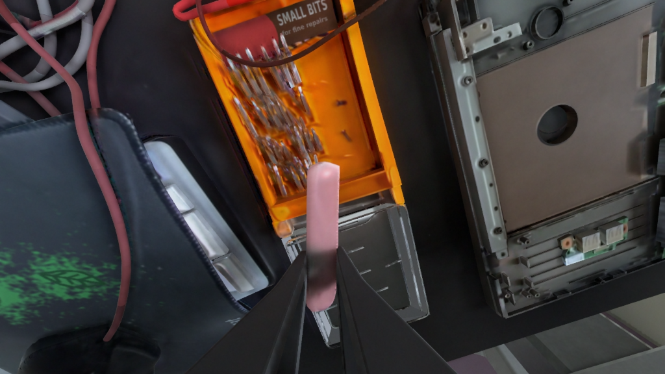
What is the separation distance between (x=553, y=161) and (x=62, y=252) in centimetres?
32.3

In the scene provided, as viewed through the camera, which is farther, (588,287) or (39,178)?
(588,287)

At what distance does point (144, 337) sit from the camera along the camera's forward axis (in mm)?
151

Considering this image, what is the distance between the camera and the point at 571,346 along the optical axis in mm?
298

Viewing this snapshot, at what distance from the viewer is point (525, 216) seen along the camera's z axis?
0.15 metres

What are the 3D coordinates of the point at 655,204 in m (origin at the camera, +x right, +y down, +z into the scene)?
(0.250, 0.013, 0.158)

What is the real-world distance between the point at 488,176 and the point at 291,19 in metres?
0.16

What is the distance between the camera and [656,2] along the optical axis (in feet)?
0.40

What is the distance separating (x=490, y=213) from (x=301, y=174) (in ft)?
0.44

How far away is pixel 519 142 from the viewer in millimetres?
141

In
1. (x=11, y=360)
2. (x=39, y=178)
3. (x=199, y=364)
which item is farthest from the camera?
(x=11, y=360)

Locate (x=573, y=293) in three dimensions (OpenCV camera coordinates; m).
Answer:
(0.205, 0.091, 0.174)

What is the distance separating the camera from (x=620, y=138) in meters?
0.14

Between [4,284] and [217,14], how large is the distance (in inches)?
8.13

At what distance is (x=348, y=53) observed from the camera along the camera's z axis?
0.411 ft

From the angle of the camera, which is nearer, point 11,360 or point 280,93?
point 280,93

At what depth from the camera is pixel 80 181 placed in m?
0.11
